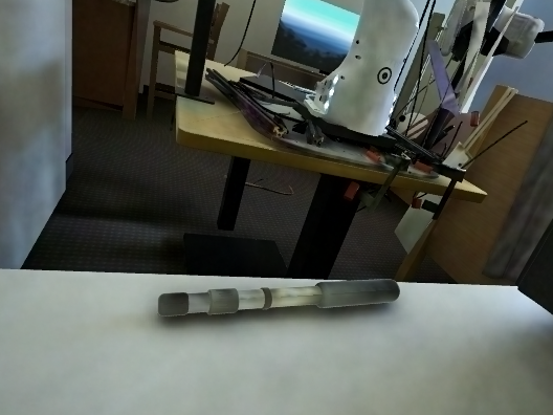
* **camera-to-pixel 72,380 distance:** 120 mm
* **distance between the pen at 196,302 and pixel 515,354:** 196 mm
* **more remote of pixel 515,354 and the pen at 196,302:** pixel 515,354
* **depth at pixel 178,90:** 739 mm
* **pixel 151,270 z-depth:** 1318 mm
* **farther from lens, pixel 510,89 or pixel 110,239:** pixel 110,239
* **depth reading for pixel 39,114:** 1186 mm
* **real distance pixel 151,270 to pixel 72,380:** 1280 mm
